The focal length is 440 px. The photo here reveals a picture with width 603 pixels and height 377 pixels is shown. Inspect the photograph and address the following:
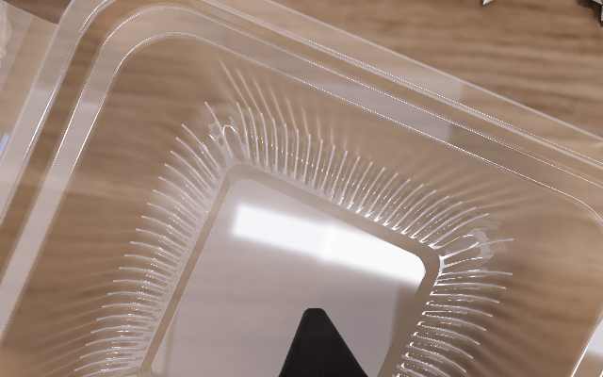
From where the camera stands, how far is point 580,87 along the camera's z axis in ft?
0.41

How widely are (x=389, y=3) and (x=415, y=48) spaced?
0.01m

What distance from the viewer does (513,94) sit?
0.407 feet

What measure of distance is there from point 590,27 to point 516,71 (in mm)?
23

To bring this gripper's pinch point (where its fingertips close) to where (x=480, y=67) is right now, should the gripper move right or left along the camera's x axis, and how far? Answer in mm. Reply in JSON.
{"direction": "right", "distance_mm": 47}

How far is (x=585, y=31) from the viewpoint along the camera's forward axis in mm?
123

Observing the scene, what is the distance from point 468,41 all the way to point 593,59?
0.04m

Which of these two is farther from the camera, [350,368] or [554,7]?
[554,7]

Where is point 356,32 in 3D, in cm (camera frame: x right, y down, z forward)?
(1.5, -4.4, 12.5)

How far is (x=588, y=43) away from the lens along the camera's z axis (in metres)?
0.12

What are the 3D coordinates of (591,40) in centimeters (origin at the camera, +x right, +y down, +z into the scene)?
(8.0, -4.1, 12.3)

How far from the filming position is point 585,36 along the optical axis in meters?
0.12

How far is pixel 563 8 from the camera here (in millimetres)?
123

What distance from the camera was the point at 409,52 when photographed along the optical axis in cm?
12.5

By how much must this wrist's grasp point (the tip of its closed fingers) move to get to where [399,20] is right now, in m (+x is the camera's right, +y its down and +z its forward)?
(0.024, -0.082, 0.012)

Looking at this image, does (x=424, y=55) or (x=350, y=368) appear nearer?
(x=350, y=368)

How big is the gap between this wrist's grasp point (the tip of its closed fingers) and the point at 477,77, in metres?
0.08

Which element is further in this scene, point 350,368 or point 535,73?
point 535,73

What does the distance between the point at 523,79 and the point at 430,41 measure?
0.03 metres

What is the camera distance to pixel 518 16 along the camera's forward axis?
0.12m

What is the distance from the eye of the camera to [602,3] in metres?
0.12

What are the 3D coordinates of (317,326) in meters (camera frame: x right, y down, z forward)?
(0.004, 0.030, 0.097)

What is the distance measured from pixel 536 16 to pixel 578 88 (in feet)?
0.08
